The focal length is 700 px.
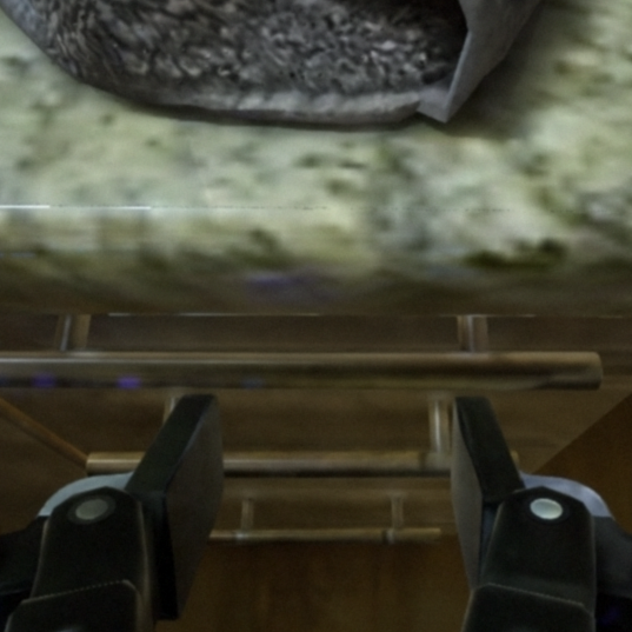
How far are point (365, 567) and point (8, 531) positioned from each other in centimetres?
41.6

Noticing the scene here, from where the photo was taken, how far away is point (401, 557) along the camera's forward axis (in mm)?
899

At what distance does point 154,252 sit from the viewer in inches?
5.64

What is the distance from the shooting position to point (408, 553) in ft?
2.96

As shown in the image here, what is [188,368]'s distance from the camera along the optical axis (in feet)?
0.70

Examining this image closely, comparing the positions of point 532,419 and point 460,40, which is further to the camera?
point 532,419

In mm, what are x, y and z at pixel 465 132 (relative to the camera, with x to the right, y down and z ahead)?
(32, -39, 148)

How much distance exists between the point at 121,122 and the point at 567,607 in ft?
0.42

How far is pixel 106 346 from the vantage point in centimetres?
27.8

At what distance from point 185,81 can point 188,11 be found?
0.01 metres

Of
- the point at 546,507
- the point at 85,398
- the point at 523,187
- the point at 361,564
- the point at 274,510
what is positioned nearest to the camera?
the point at 546,507

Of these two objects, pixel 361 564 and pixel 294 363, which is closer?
pixel 294 363

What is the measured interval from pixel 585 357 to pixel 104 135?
0.484ft

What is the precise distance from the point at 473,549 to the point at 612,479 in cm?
92.0

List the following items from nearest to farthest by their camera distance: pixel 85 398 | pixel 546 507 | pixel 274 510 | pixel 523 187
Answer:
1. pixel 546 507
2. pixel 523 187
3. pixel 85 398
4. pixel 274 510

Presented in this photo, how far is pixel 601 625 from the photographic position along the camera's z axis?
0.09 m

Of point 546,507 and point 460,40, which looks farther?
point 460,40

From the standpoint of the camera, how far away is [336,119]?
0.481ft

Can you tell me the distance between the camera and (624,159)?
144 mm

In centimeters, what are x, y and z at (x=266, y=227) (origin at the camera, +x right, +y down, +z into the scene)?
(-1.0, -1.8, 14.1)

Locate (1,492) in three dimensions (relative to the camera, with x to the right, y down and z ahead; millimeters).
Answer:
(-244, 137, 572)

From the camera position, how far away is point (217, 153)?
5.81 inches

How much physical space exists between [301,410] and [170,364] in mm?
148
